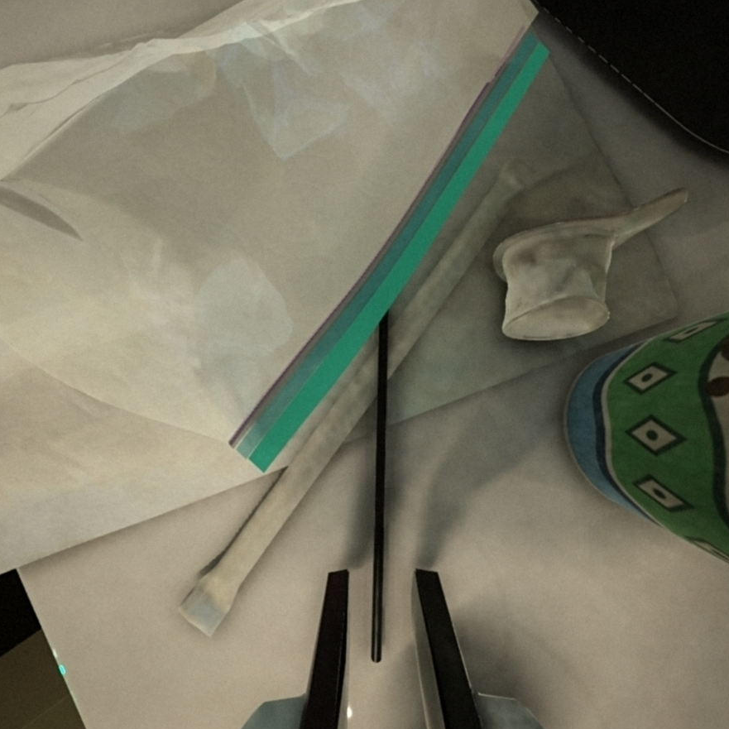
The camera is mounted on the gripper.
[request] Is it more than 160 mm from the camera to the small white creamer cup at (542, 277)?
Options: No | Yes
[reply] No
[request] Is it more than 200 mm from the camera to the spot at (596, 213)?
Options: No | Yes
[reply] No
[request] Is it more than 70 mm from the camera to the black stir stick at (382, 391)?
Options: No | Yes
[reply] Yes
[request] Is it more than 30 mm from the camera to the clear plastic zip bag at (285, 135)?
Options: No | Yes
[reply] Yes
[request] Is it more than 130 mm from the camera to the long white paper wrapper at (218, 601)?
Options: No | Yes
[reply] No
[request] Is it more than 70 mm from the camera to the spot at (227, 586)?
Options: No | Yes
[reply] Yes
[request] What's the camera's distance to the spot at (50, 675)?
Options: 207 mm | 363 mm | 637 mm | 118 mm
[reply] 637 mm
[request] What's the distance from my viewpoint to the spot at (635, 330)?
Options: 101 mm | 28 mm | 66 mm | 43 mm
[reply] 101 mm
